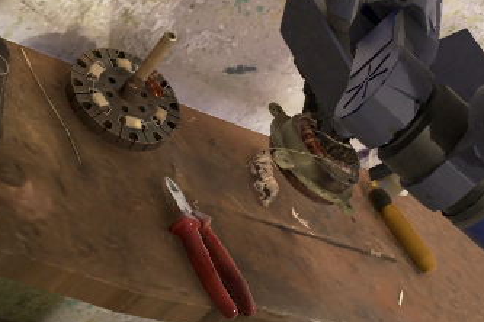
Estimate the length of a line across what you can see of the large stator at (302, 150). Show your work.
Physical size ≈ 9.6 cm
Endpoints: (269, 137), (358, 172)
Apparent size = √((358 - 269)² + (172 - 137)²) = 96 px
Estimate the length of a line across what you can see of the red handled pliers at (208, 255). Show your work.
Physical size ≈ 17.0 cm
Endpoints: (162, 178), (246, 317)
Apparent size = √((246 - 162)² + (317 - 178)²) = 162 px
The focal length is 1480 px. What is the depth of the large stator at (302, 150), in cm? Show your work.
Depth = focal length × physical size / apparent size = 1480 × 9.6 / 96 = 148.0 cm
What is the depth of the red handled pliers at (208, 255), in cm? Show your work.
Depth = focal length × physical size / apparent size = 1480 × 17.0 / 162 = 155.3 cm
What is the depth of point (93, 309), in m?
2.12
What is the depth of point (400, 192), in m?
2.03
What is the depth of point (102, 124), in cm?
154.1
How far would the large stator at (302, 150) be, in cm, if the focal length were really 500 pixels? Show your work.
Depth = focal length × physical size / apparent size = 500 × 9.6 / 96 = 50.0 cm
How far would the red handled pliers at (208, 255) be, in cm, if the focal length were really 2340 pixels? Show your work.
Depth = focal length × physical size / apparent size = 2340 × 17.0 / 162 = 245.6 cm
